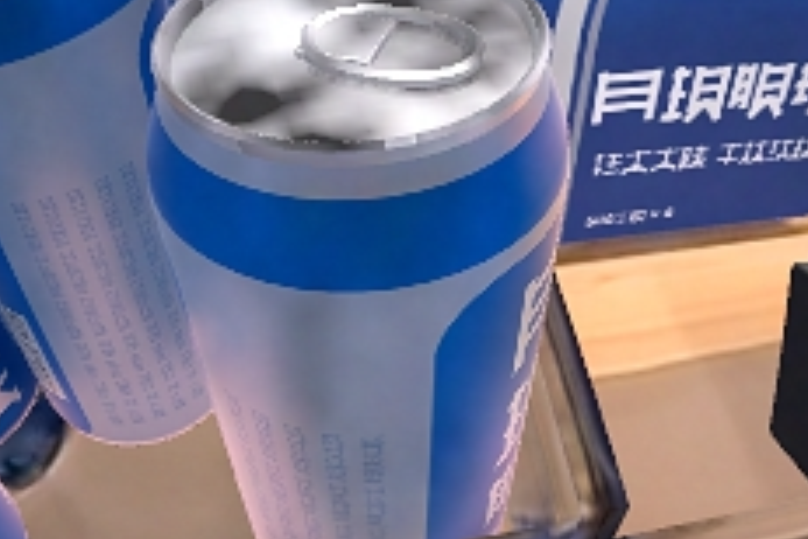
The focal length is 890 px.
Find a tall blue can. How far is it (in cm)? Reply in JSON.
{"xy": [379, 169], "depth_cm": 10.2}
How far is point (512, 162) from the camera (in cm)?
11.0
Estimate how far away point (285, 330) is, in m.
0.120
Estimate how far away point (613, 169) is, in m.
0.284
